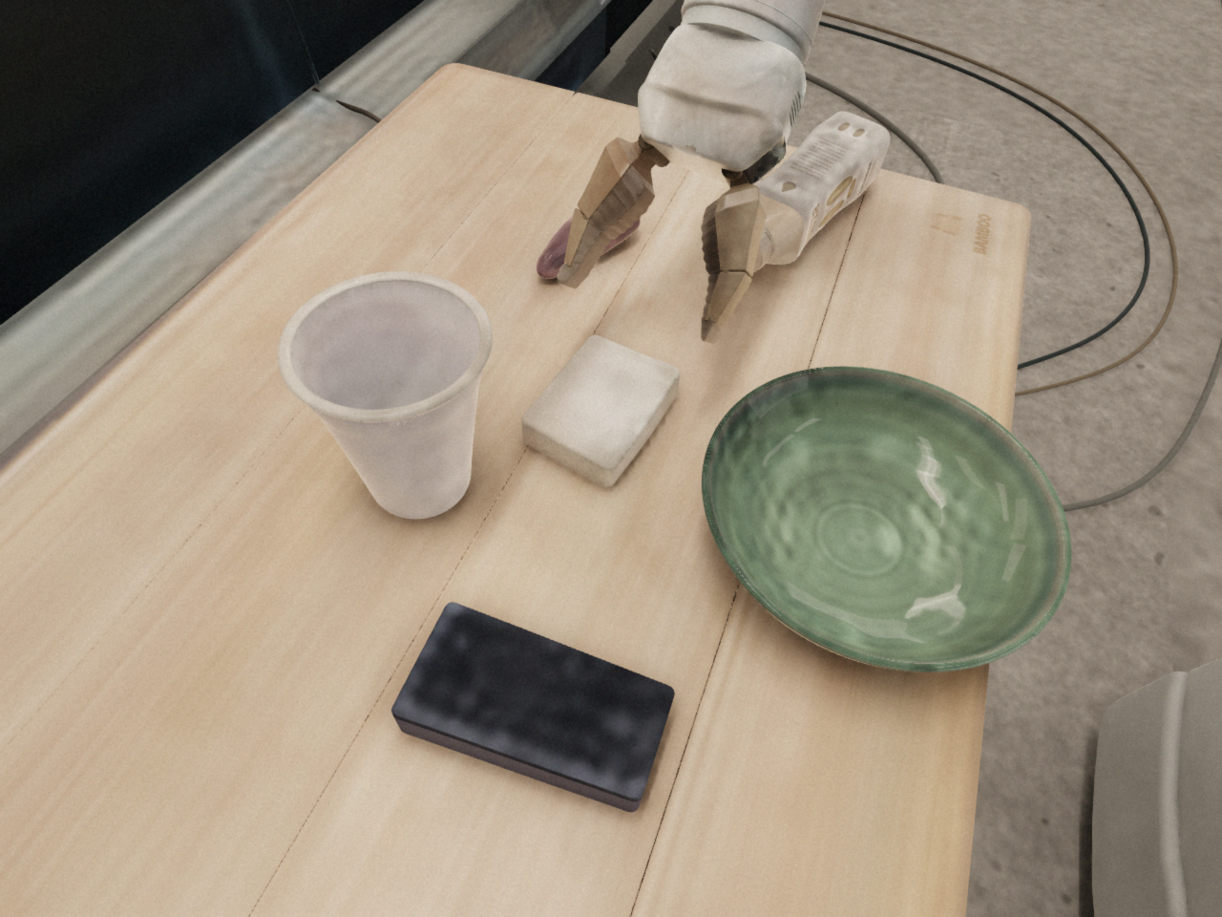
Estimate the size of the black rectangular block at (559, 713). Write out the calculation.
Actual size ≈ 12.8 cm
Opposite edges: (415, 662), (657, 748)
Apparent size = √((657 − 415)² + (748 − 662)²) = 257 px
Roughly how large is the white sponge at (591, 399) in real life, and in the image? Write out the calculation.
Actual size ≈ 7.5 cm
Opposite edges: (555, 375), (649, 437)
Apparent size = √((649 − 555)² + (437 − 375)²) = 113 px
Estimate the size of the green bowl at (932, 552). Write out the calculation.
Actual size ≈ 20.4 cm
Opposite edges: (713, 433), (1059, 606)
Apparent size = √((1059 − 713)² + (606 − 433)²) = 387 px
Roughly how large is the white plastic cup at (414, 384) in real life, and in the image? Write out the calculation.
Actual size ≈ 12.0 cm
Opposite edges: (336, 284), (471, 458)
Apparent size = √((471 − 336)² + (458 − 284)²) = 220 px
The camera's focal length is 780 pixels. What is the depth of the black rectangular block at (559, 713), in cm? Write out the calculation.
Depth = focal length × actual size ÷ apparent size = 780 × 12.8 ÷ 257 = 38.8 cm
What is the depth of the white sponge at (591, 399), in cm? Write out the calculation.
Depth = focal length × actual size ÷ apparent size = 780 × 7.5 ÷ 113 = 51.8 cm
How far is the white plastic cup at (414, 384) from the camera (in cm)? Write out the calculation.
Depth = focal length × actual size ÷ apparent size = 780 × 12.0 ÷ 220 = 42.5 cm
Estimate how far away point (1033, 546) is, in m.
0.441
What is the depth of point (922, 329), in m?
0.603
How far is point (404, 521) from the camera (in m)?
0.477
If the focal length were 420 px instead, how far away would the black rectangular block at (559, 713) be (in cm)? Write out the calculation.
Depth = focal length × actual size ÷ apparent size = 420 × 12.8 ÷ 257 = 20.9 cm
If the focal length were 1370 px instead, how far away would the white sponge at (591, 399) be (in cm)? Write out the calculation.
Depth = focal length × actual size ÷ apparent size = 1370 × 7.5 ÷ 113 = 90.9 cm
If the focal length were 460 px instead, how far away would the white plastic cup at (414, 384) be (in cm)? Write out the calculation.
Depth = focal length × actual size ÷ apparent size = 460 × 12.0 ÷ 220 = 25.1 cm
